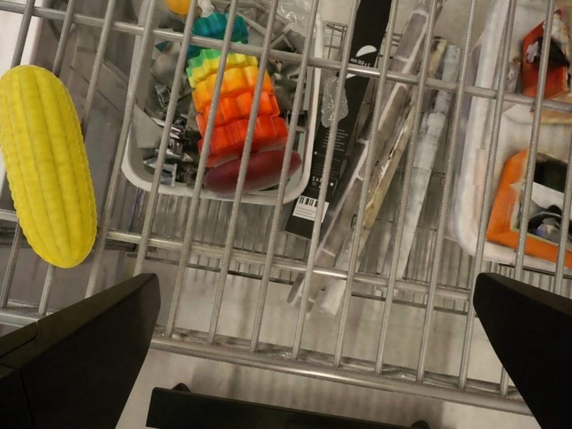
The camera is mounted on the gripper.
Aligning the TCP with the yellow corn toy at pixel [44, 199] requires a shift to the left.
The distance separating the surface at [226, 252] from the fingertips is 8.9cm.
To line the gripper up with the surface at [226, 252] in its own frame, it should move 3.6cm to the left and 2.3cm down.
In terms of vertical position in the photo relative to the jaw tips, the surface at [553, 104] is further up.
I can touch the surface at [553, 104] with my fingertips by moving 13.0cm to the right, 4.3cm up and 11.2cm forward.
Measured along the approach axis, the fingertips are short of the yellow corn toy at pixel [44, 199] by 6.2cm.
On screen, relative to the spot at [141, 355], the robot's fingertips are higher.
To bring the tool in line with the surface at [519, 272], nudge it right.
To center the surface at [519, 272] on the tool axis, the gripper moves 10.5cm to the right and 3.3cm down.
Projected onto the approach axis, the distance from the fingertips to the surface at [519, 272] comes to 7.5cm.
